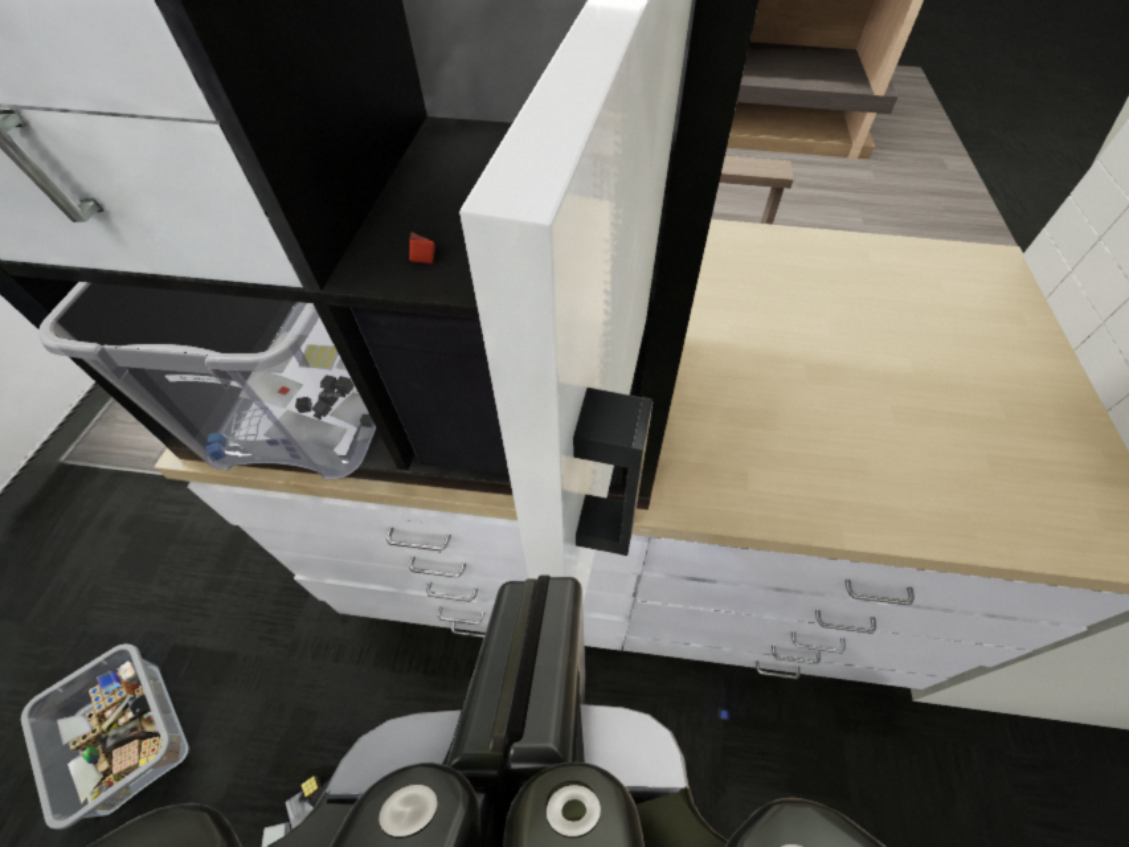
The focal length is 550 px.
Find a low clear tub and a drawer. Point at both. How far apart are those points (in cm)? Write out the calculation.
Low clear tub: pixel (65, 696), depth ≈ 139.6 cm
Drawer: pixel (682, 585), depth ≈ 102.5 cm
Offset in the image plane ≈ 155.7 cm
Depth offset = 139.6 − 102.5 = 37.1 cm
Straight-line distance = √(offset in the image plane² + depth offset²) = √(155.7² + 37.1²) = 160.1 cm
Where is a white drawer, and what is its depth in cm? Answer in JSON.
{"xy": [12, 205], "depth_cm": 52.0}
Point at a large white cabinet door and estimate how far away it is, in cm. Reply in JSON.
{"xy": [551, 219], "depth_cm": 9.0}
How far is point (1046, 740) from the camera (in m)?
1.464
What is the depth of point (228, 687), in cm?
149.6
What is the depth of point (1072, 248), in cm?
111.6
